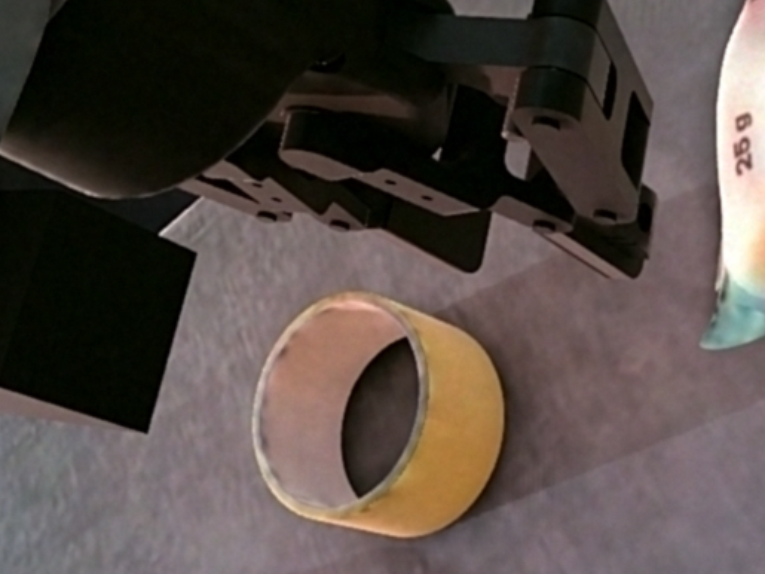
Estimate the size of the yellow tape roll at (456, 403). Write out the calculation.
Actual size ~ 9.8 cm
Edge pixels: (258, 385), (500, 445)
Size in the image = sqrt((500 - 258)**2 + (445 - 385)**2) = 249 px
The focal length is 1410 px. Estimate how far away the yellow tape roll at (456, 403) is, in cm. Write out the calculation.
Distance = focal length * actual size / size in the image = 1410 * 9.8 / 249 = 55.5 cm
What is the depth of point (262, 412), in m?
0.555
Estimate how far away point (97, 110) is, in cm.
21.4
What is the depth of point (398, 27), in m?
0.244
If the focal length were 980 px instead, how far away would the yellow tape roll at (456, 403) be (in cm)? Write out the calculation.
Distance = focal length * actual size / size in the image = 980 * 9.8 / 249 = 38.6 cm
